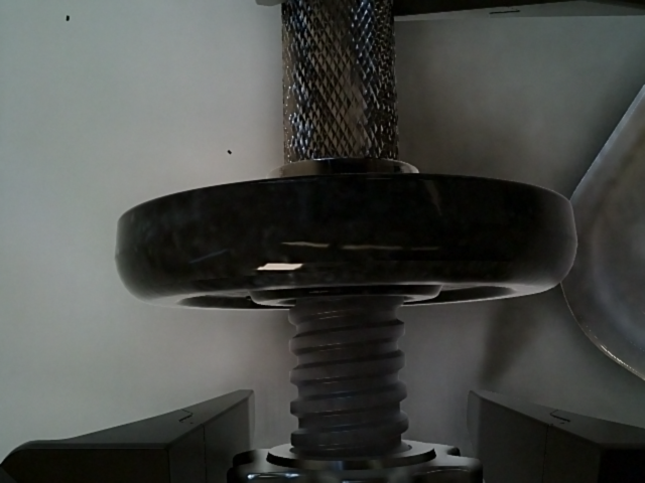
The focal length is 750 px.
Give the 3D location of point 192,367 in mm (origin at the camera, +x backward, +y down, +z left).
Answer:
(-211, 36, 37)

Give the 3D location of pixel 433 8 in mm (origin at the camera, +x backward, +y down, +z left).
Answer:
(-155, -48, -23)

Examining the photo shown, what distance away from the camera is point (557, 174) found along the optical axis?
0.200 m

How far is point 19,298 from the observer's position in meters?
0.218

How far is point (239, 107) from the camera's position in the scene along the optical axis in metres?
0.210

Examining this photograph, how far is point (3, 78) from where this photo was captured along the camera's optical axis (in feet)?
0.716

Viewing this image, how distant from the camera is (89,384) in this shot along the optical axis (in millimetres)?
215

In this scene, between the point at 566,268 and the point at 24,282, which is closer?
the point at 566,268

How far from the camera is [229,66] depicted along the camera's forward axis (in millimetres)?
210

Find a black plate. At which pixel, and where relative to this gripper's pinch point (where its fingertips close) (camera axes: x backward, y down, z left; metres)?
(220, 229), offset (0.080, -0.044, 0.026)

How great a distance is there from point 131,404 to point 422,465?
104 millimetres

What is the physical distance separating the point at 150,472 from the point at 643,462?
0.081 metres

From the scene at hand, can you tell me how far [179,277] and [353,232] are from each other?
31 mm

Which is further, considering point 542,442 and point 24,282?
point 24,282

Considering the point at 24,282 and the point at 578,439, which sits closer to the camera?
the point at 578,439

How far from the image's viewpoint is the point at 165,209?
0.124 metres

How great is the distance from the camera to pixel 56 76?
0.710 ft

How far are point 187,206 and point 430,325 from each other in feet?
0.334
